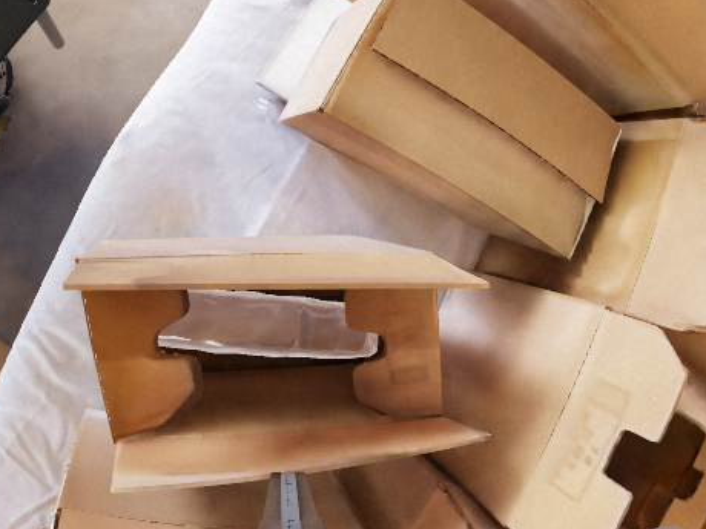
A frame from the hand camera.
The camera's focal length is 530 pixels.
1. Depth estimate for the brown cardboard box at [353, 407], please. Use mm. Format: JSON
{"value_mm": 295}
2. Guess how far the surface at [488, 112] is from the lens. Use mm. Format: JSON
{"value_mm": 266}
3. Which has the lower depth value, the surface at [685, 54] or the surface at [22, 220]? Format: JSON
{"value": "surface at [685, 54]"}
4. What's the distance from my viewpoint to the surface at [25, 220], in mm? Format: JSON
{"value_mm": 816}
5. What depth would a depth sensor at the camera report for the surface at [705, 189], in mm? Format: JSON
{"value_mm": 248}
6. does the camera sit more than 620 mm from the surface at [476, 466]
Format: JSON
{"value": false}
